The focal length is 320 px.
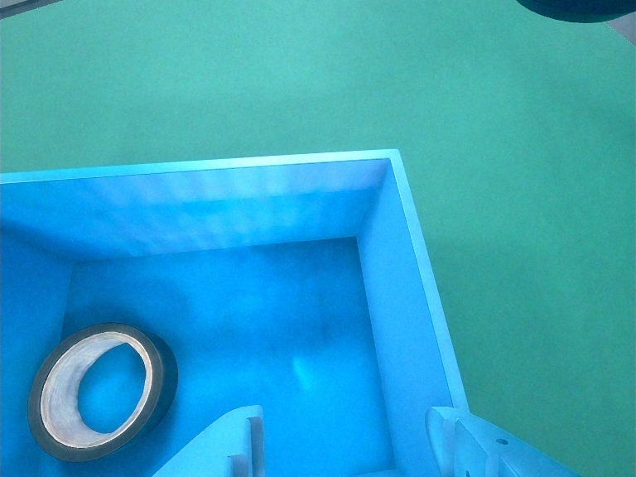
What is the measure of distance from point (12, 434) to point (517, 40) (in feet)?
1.277

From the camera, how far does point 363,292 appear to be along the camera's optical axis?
17.2 cm

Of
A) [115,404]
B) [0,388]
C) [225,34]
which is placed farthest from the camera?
[225,34]

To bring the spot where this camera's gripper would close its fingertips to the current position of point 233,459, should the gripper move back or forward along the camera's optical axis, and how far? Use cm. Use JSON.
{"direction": "back", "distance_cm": 2.0}

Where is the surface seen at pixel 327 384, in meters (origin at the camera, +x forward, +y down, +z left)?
(0.154, 0.070, -0.005)

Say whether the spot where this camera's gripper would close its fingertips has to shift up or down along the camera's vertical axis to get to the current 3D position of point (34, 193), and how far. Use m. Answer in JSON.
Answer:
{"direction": "up", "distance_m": 0.051}

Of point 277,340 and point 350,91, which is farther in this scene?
point 350,91

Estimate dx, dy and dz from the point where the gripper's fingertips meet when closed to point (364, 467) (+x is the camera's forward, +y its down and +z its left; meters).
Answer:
(0.079, 0.065, -0.014)

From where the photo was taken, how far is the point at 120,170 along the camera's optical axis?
0.356 feet

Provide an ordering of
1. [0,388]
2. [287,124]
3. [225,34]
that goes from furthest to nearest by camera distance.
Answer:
[225,34]
[287,124]
[0,388]

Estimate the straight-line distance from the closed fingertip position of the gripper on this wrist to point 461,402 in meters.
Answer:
0.041

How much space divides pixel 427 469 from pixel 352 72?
238mm

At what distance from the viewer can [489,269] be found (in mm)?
185

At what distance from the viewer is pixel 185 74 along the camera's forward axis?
229 mm

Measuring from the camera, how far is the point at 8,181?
4.12 inches

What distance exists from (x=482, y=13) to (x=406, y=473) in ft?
1.086

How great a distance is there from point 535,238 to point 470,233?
3.9 centimetres

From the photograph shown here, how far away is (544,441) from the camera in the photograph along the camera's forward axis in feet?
0.503

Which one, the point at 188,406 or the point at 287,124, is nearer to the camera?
the point at 188,406

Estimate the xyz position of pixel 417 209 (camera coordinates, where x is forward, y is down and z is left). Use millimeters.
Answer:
(197, -18, -61)

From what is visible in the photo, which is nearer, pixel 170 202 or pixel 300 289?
pixel 170 202

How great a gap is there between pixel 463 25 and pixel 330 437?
31.0cm

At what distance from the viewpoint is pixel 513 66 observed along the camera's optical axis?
0.812ft

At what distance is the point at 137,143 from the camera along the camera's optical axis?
0.674 feet

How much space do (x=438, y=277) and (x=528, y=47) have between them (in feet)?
0.702

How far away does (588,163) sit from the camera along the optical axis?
0.216 metres

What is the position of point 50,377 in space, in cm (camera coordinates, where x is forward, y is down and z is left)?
(13.3, 5.7, 11.0)
